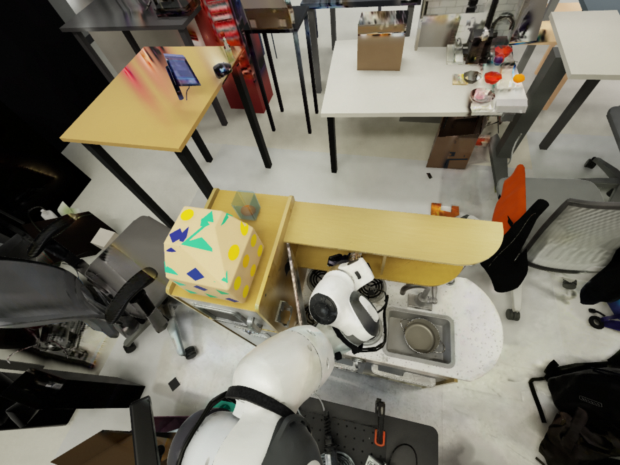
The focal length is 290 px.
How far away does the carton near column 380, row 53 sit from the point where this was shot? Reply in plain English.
The carton near column 380, row 53 has a depth from the camera of 1.85m.
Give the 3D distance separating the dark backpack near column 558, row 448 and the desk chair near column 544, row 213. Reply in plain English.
The vector from the dark backpack near column 558, row 448 to the desk chair near column 544, row 213 has a length of 1.03m.
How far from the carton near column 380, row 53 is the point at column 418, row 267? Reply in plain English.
The distance of the point at column 418, row 267 from the carton near column 380, row 53 is about 1.54m.
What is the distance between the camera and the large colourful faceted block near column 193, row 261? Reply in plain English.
The depth of the large colourful faceted block near column 193, row 261 is 0.68m.
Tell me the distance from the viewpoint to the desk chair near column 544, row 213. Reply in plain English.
The z-distance from the camera to the desk chair near column 544, row 213 is 1.40m.
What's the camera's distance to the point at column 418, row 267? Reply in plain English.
The depth of the point at column 418, row 267 is 0.97m.
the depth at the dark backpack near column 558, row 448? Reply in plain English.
The distance from the camera to the dark backpack near column 558, row 448 is 1.25m.
